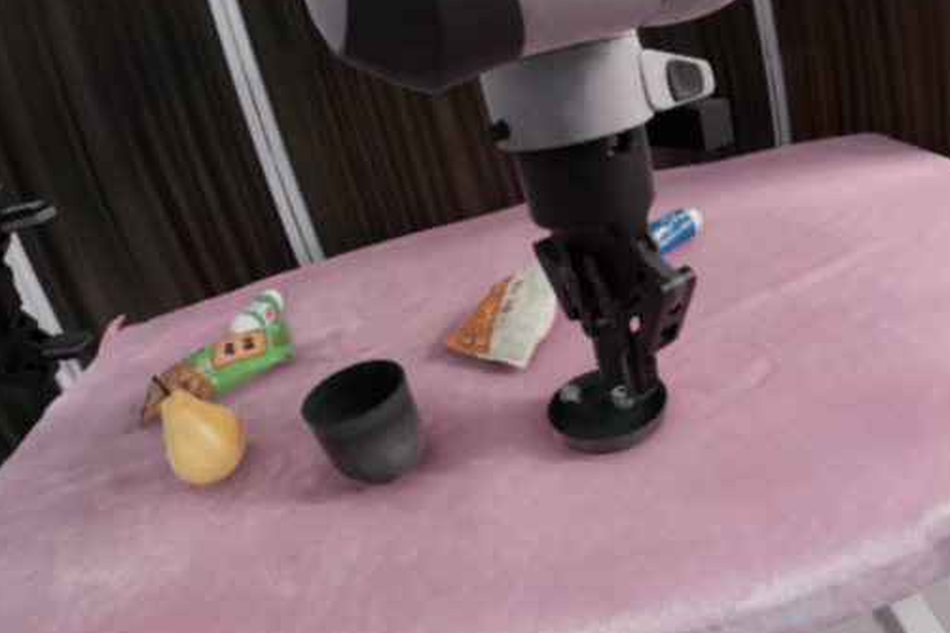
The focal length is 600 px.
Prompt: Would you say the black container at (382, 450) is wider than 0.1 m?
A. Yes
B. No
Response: B. No

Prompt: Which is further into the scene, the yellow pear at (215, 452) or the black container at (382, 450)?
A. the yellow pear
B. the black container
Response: A. the yellow pear

